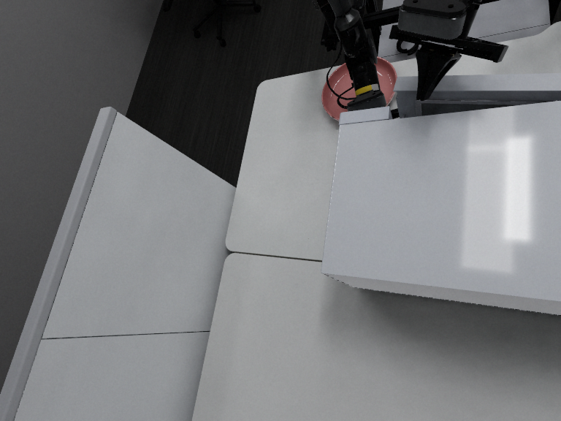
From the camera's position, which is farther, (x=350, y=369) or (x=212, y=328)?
(x=212, y=328)

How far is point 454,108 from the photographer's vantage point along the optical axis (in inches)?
21.66

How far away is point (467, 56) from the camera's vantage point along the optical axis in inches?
30.74

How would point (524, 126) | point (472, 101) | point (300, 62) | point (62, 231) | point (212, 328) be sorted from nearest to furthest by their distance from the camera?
point (524, 126), point (472, 101), point (62, 231), point (212, 328), point (300, 62)

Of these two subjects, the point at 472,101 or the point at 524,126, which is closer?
the point at 524,126

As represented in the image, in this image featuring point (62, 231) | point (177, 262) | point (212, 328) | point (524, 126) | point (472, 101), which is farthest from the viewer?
point (212, 328)

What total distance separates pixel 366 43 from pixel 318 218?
0.424 m

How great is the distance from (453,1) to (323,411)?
76.3cm

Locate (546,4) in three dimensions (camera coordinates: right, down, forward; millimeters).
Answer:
(793, -616, 930)

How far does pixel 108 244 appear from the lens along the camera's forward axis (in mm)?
628

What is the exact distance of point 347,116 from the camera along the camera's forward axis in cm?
58.4

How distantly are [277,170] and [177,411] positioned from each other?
0.699 meters

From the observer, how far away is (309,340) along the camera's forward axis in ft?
2.435

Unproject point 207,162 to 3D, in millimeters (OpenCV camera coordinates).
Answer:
(-508, -331, 2157)

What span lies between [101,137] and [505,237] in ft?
2.298

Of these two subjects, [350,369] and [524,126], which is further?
[350,369]

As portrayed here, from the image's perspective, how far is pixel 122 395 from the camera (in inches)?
26.10

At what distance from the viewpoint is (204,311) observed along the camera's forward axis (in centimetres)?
88.7

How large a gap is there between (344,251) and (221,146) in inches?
70.26

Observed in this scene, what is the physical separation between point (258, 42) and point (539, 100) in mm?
2183

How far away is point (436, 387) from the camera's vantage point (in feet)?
1.992

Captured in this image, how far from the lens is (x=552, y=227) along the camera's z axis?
39.7cm

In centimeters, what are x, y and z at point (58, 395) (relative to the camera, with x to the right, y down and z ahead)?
(-39.3, 32.7, 55.3)
